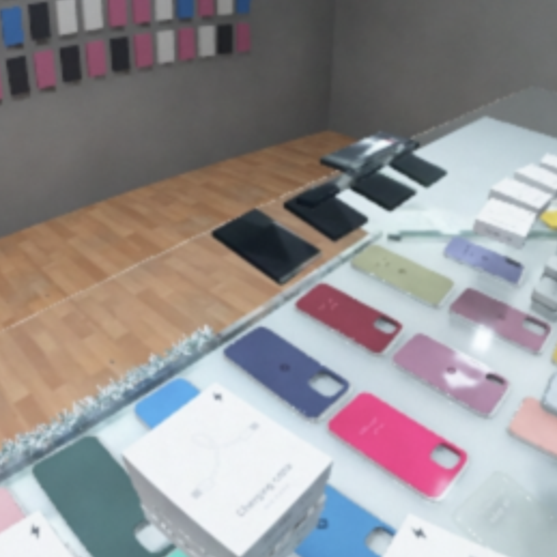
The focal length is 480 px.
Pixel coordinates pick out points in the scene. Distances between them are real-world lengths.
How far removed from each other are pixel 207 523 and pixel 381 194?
1.577ft

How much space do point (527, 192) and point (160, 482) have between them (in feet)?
2.071

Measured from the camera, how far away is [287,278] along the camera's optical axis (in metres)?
0.441

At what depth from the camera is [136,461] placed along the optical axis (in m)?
0.215

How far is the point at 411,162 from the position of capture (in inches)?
27.08

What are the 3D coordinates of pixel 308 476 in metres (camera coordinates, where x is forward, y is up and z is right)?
(0.213, -0.094, 0.014)

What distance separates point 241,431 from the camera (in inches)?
9.21

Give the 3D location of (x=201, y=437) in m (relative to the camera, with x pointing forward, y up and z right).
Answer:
(0.229, -0.080, -0.038)

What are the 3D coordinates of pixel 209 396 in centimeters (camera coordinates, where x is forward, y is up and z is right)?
(25.2, -6.4, -3.7)

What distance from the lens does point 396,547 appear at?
0.182 m

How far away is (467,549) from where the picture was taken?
0.585 feet

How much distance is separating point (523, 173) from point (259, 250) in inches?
19.11

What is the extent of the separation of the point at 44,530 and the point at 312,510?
136 millimetres

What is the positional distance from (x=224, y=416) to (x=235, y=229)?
0.970 feet

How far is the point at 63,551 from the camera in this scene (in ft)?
0.548

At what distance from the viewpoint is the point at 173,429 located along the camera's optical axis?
233 millimetres

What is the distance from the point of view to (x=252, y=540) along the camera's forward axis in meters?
0.185
